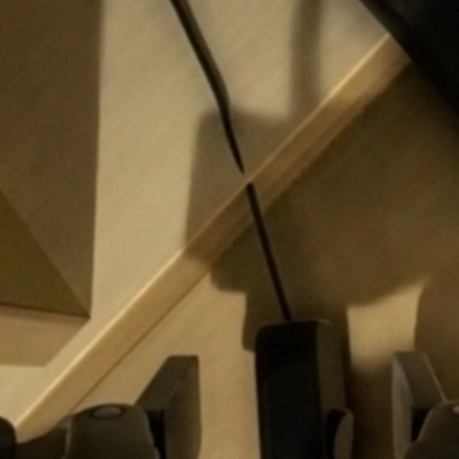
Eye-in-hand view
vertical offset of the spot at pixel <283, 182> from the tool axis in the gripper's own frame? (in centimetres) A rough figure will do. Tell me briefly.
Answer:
You'd move 4 centimetres up.
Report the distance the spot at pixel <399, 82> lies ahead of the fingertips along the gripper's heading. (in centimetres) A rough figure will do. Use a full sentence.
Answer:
Only counting the approach direction, the spot at pixel <399, 82> is forward of the fingertip plane by 4 centimetres.
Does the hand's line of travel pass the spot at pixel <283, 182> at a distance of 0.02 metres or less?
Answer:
no
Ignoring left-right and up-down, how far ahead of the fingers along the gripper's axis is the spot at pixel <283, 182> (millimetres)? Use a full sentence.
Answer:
Only counting the approach direction, the spot at pixel <283, 182> is forward of the fingertip plane by 37 millimetres.
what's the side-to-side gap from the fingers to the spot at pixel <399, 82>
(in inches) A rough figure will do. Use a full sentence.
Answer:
Lining my fingers up with the spot at pixel <399, 82> takes a sideways move of 1 inch right.
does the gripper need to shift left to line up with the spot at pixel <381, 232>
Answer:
no
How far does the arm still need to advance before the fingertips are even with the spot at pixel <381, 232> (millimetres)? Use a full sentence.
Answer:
For the fingertips to be even with the spot at pixel <381, 232>, the arm must advance 29 millimetres.
